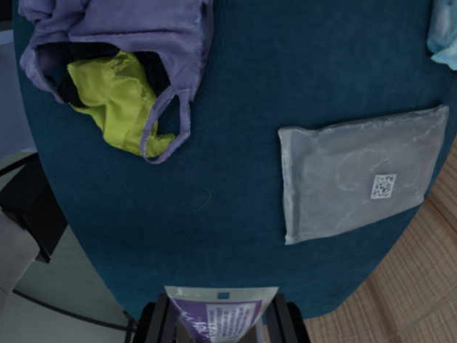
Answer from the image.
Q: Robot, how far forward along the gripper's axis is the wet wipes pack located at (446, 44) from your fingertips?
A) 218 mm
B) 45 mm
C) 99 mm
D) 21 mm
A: C
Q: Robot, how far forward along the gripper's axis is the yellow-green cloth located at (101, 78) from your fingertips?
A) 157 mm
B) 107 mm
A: B
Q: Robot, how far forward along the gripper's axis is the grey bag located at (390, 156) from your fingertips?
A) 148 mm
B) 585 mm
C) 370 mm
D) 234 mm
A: A
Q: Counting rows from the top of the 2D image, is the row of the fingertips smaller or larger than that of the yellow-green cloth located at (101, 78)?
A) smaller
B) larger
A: B
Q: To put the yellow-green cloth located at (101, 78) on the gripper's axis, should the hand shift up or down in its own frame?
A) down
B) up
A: B
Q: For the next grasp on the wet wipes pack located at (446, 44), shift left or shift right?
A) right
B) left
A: A
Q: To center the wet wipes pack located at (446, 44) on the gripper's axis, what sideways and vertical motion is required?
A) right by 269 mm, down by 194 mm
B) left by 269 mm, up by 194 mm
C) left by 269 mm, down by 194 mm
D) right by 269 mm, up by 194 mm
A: D
